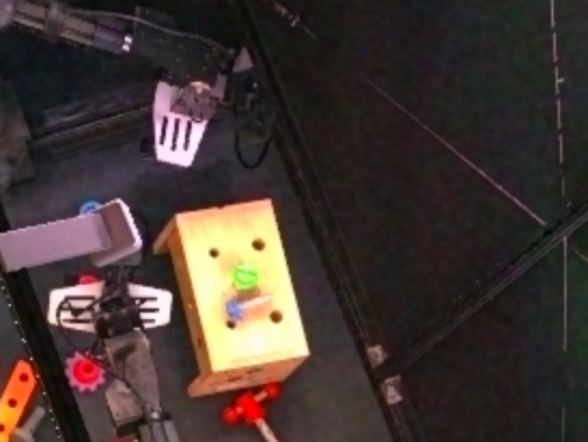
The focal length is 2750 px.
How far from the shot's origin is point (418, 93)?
3.207 metres

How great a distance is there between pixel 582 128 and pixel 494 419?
535 millimetres

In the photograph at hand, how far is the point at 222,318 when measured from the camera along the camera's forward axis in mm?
3376

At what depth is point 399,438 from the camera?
11.509 feet

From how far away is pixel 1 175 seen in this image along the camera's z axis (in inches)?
135.81

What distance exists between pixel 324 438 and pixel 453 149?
1.734 ft

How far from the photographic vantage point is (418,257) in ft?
10.969

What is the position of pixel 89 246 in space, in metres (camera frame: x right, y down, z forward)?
(-0.159, 0.020, 2.137)

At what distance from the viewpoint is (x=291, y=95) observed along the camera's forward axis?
356.9 cm

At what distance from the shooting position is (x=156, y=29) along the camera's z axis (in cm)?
312.3

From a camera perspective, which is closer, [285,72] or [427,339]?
[427,339]

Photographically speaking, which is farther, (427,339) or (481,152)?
(427,339)

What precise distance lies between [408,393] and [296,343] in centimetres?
19.0

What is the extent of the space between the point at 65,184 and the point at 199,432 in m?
0.361

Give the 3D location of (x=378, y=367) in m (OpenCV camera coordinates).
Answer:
(0.107, 0.186, 3.500)

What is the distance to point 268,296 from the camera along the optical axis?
3.367 meters

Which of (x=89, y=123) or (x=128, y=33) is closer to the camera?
(x=128, y=33)
